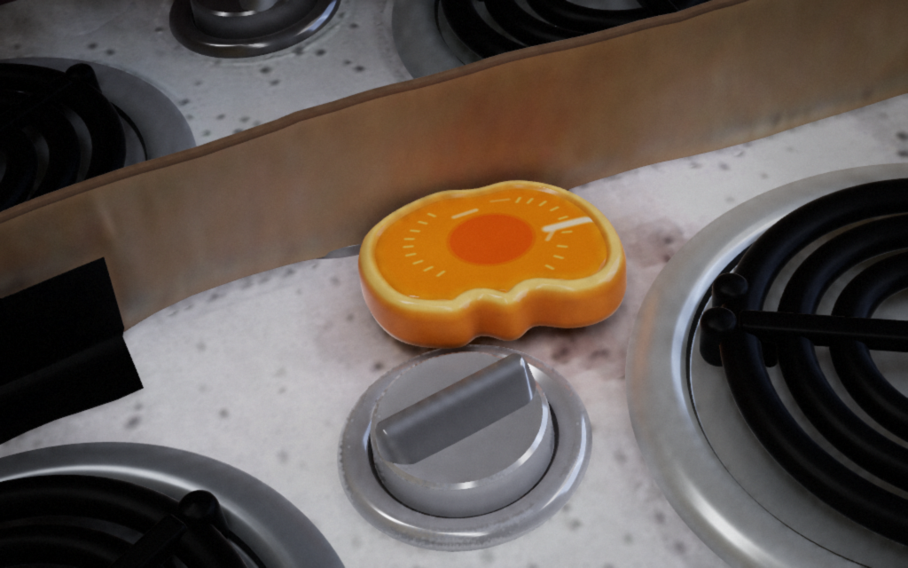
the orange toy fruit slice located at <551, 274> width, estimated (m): 0.06
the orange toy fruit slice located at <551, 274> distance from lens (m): 0.30
